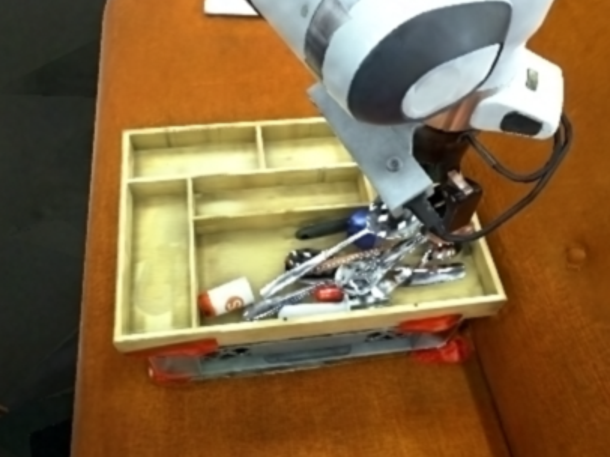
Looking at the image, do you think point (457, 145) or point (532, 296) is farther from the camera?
point (532, 296)

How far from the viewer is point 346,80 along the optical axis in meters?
0.315

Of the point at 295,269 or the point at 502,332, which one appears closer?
the point at 295,269

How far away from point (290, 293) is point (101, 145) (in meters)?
0.521

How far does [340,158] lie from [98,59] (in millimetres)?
1217

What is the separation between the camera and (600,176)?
0.597 m

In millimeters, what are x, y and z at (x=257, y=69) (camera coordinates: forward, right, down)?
(1038, -89, -299)

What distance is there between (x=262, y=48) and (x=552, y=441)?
32.49 inches

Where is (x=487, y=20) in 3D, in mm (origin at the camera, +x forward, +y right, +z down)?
(311, 103, -118)

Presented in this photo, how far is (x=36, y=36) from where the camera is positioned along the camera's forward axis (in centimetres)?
174.9

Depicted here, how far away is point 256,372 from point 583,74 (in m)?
0.543

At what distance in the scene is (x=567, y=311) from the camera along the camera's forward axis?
60.0cm

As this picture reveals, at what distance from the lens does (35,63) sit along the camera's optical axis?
168.2 cm

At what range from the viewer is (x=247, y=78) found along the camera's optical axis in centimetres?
102.4

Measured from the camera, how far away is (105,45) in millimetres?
1129

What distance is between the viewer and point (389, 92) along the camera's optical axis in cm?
31.2

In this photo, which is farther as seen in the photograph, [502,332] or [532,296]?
[502,332]
